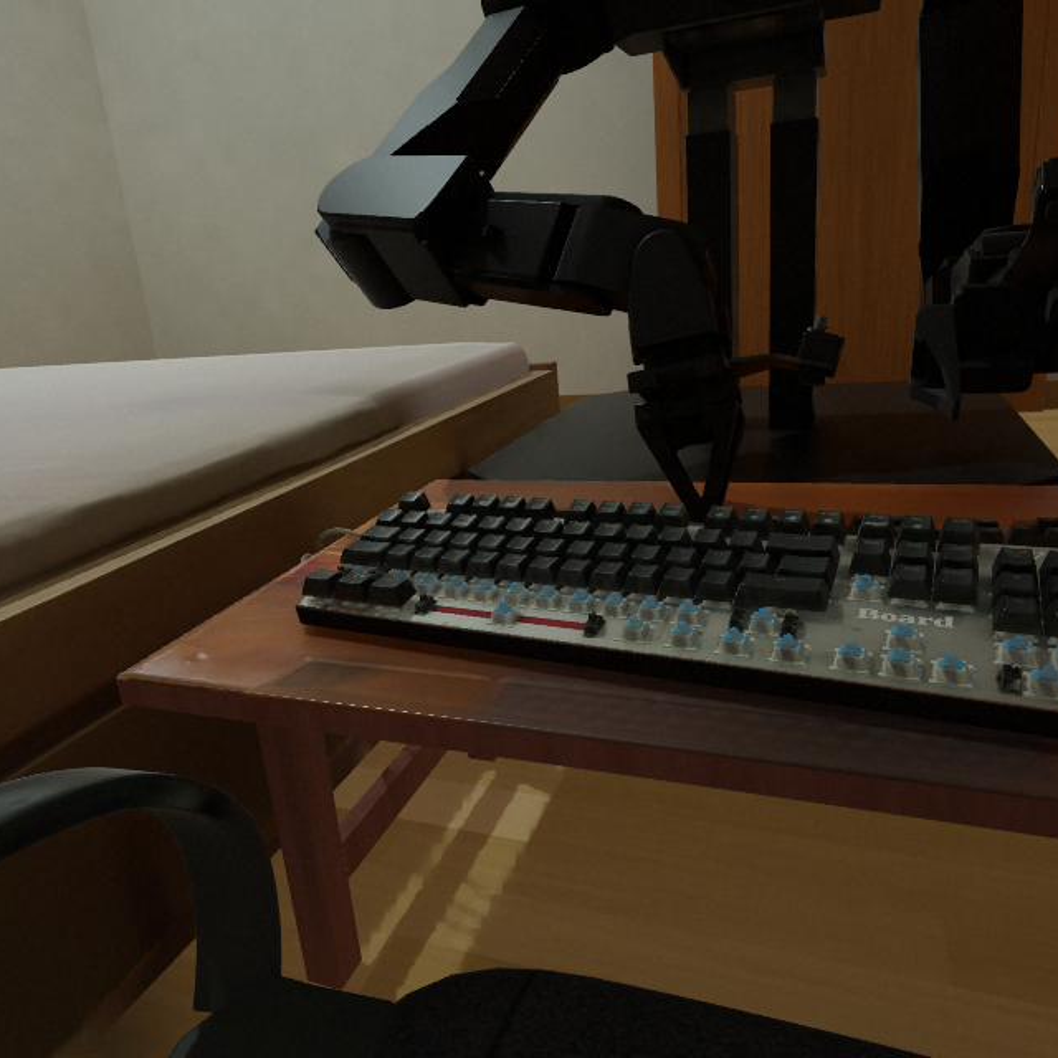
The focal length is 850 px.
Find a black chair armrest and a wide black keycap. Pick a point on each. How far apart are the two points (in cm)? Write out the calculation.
Black chair armrest: pixel (235, 939), depth ≈ 52.4 cm
Wide black keycap: pixel (807, 599), depth ≈ 40.3 cm
Offset across the image ≈ 37.9 cm
Depth offset = 52.4 - 40.3 = 12.1 cm
Straight-line distance = √(offset across the image² + depth offset²) = √(37.9² + 12.1²) = 39.8 cm
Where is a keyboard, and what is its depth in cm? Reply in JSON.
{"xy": [943, 647], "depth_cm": 37.2}
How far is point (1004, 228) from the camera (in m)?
0.646
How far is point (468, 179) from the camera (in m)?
0.698
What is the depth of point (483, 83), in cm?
82.5
